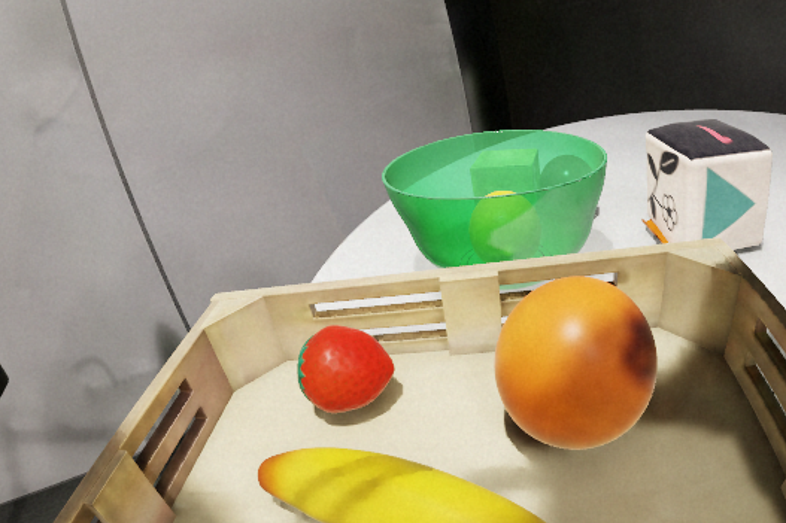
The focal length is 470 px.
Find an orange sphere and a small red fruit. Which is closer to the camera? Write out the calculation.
Orange sphere: pixel (598, 350), depth ~ 14.1 cm
Small red fruit: pixel (337, 383), depth ~ 21.5 cm
Depths: 14.1 < 21.5
Closer to the camera: orange sphere
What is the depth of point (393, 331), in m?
0.30
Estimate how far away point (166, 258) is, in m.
1.15
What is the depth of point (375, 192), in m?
1.30
